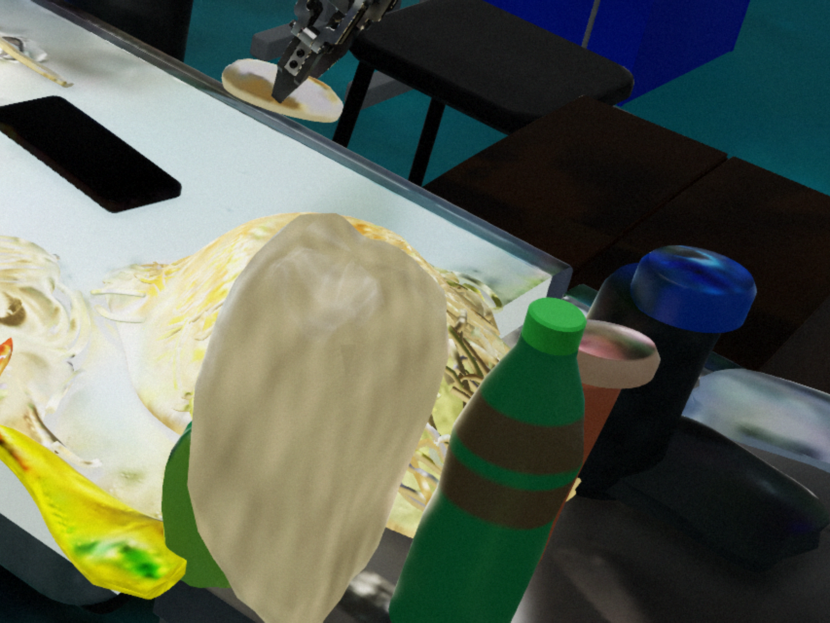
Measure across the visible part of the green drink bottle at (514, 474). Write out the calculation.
True size ≈ 6.6 cm
Endpoints: (446, 450), (567, 493)
Apparent size = √((567 − 446)² + (493 − 450)²) = 128 px
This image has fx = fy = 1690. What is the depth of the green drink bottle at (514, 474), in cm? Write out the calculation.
Distance = focal length × true size / apparent size = 1690 × 6.6 / 128 = 87.1 cm
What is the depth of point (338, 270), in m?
0.805
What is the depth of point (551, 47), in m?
2.388
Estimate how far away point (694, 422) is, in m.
1.131
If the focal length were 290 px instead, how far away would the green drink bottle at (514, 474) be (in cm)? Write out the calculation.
Distance = focal length × true size / apparent size = 290 × 6.6 / 128 = 15.0 cm
